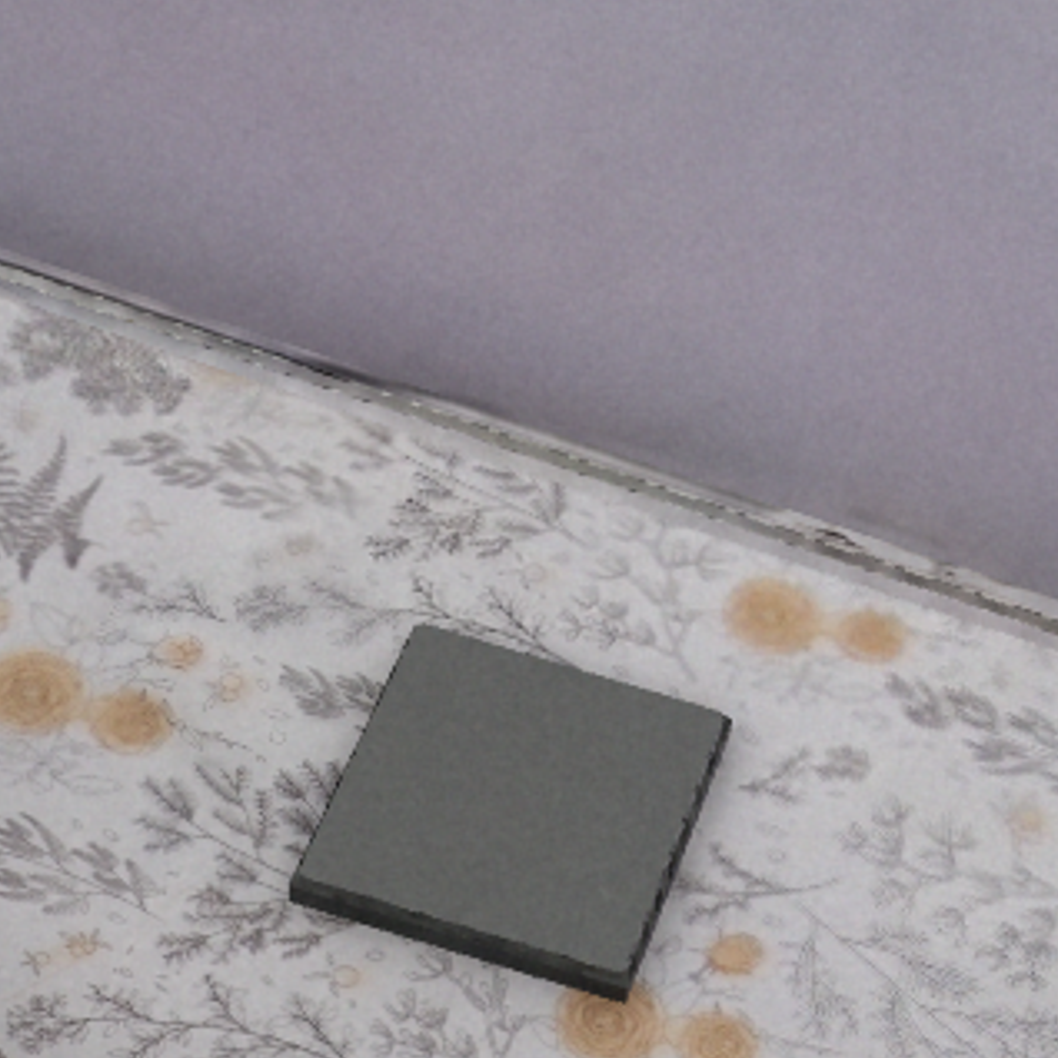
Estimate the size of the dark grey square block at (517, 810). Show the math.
Real span ≈ 13.1 cm
Edges: (349, 759), (681, 860)
Span in pixels = √((681 - 349)² + (860 - 759)²) = 347 px
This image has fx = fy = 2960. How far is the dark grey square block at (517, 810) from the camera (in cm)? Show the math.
Depth = focal length · real span / span in pixels = 2960 · 13.1 / 347 = 111.7 cm
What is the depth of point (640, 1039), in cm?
107.7
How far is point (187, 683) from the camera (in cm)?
114.4
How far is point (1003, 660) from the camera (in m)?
1.20
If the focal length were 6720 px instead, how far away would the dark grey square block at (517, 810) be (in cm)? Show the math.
Depth = focal length · real span / span in pixels = 6720 · 13.1 / 347 = 253.7 cm
